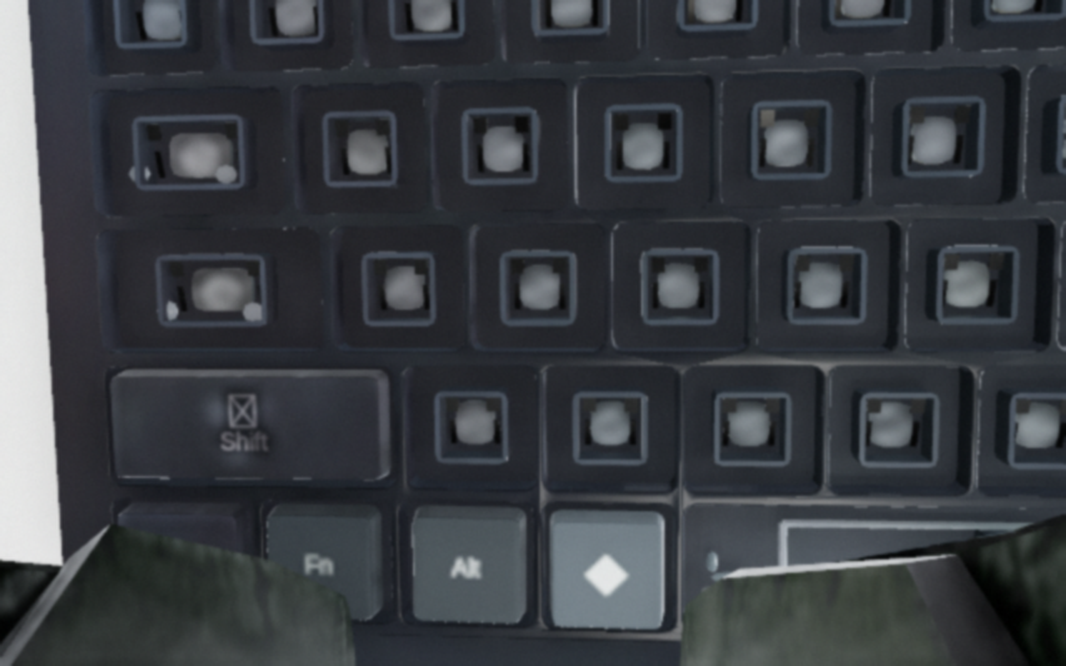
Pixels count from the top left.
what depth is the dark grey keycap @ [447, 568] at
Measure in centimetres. 13.0 cm.
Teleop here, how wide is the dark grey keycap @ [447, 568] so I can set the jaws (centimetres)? My estimate is 1.5 cm.
